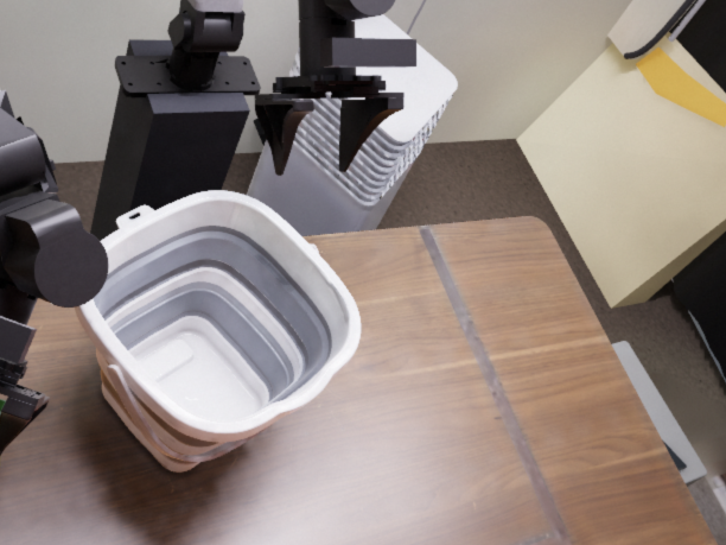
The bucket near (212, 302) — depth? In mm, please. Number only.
1020
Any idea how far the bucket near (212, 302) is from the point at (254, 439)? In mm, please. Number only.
160
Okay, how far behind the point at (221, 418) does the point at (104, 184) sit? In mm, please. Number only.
505
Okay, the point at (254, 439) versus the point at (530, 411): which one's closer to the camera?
point at (254, 439)
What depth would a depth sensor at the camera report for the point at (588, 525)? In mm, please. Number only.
1102
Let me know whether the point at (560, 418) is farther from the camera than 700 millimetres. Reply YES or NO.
YES
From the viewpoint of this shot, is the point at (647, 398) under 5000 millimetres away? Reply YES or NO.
YES
